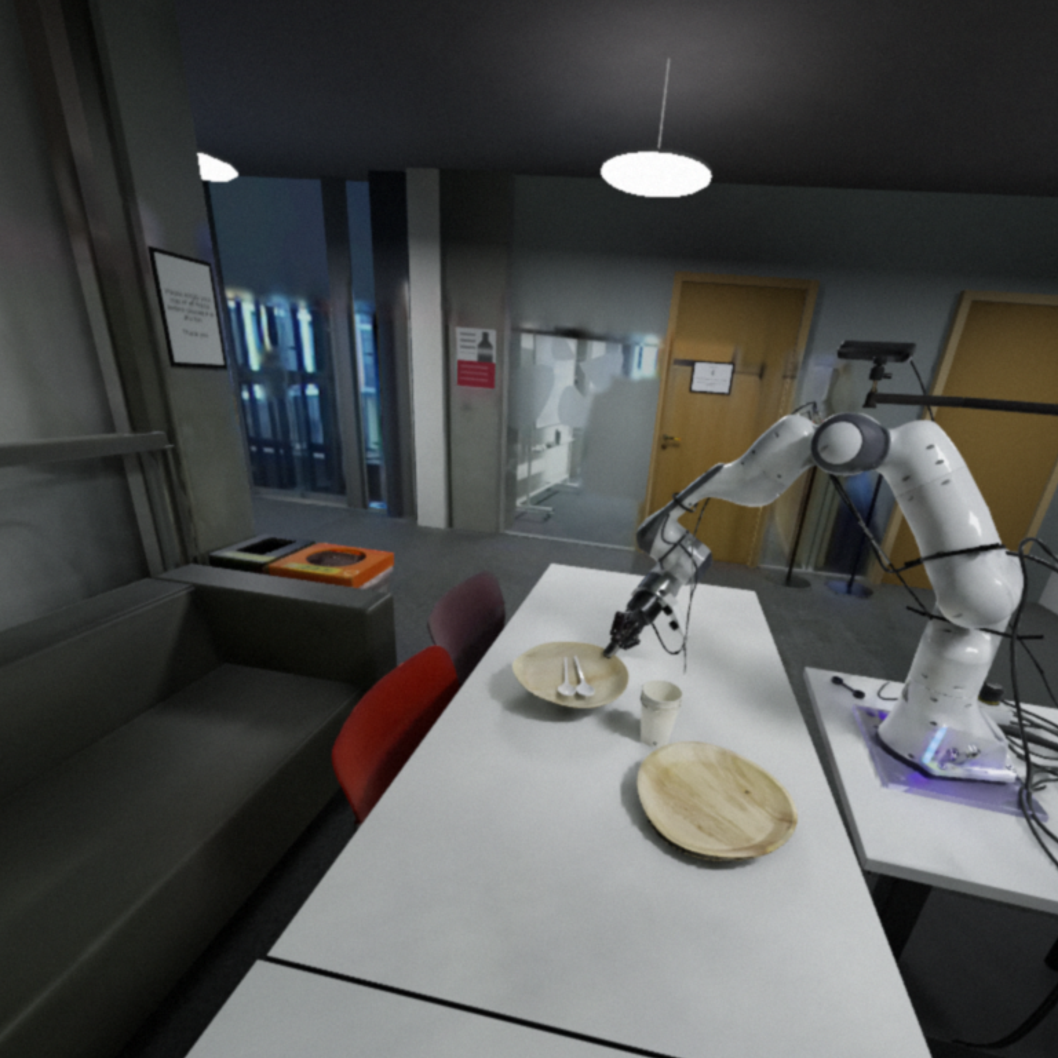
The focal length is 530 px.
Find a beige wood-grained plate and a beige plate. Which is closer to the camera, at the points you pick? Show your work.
Beige wood-grained plate: at (682, 795), depth ≈ 89.1 cm
Beige plate: at (543, 671), depth ≈ 116.8 cm
Depths: 89.1 < 116.8
Closer: beige wood-grained plate
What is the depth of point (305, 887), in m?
1.488
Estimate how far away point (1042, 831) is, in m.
0.874
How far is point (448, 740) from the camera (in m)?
0.993
